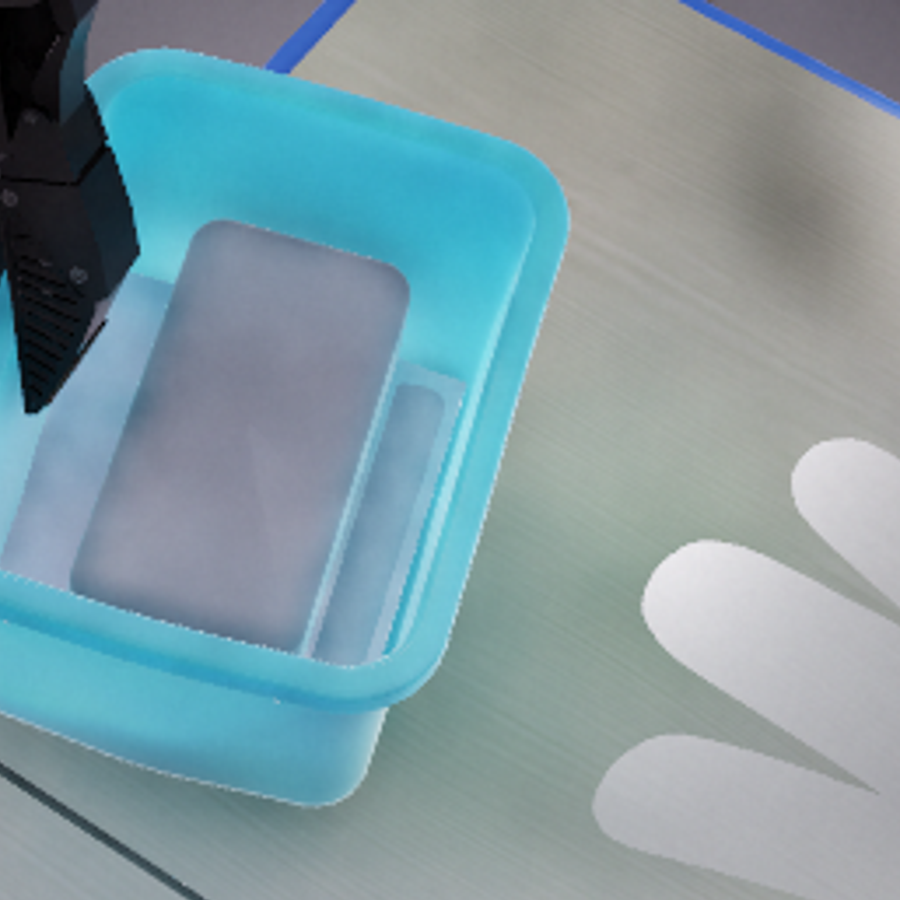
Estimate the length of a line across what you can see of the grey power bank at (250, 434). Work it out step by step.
True size ≈ 7.0 cm
Edge pixels: (133, 398), (363, 470)
Size in the image = √((363 − 133)² + (470 − 398)²) = 241 px
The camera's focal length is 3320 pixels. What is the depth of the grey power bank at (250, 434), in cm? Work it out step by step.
Distance from the camera = focal length × true size ÷ size in the image = 3320 × 7.0 ÷ 241 = 96.4 cm
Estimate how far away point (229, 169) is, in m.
1.00
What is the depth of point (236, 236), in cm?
99.3
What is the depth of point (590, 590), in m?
1.04
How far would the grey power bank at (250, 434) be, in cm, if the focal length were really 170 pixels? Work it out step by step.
Distance from the camera = focal length × true size ÷ size in the image = 170 × 7.0 ÷ 241 = 4.9 cm
